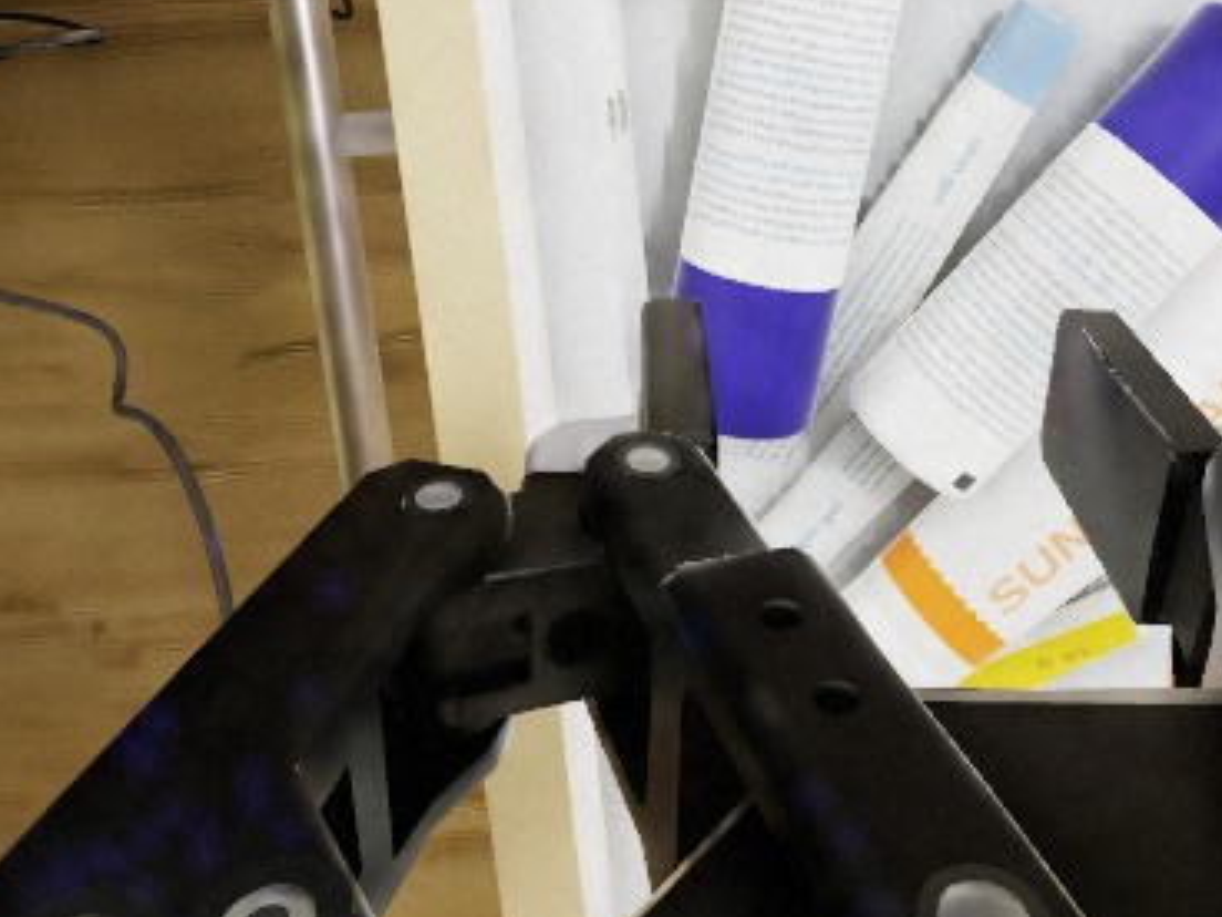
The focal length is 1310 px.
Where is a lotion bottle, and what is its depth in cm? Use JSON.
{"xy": [762, 280], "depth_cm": 28.1}
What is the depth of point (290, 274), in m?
1.062
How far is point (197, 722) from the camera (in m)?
0.086
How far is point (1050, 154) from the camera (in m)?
0.308
